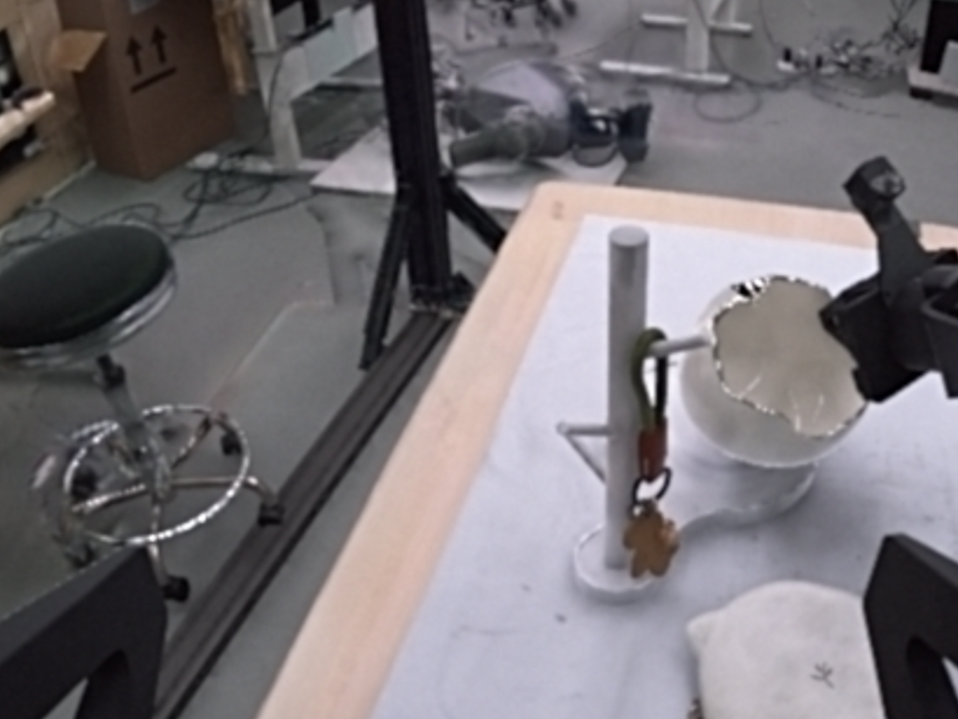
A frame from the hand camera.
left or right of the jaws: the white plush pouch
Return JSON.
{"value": "right"}
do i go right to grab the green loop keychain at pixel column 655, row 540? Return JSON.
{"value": true}
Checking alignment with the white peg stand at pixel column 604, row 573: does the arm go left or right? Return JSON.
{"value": "right"}
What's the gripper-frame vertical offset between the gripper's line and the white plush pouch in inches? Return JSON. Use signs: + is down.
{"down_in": 12}
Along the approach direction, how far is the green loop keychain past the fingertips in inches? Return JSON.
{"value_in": 12}
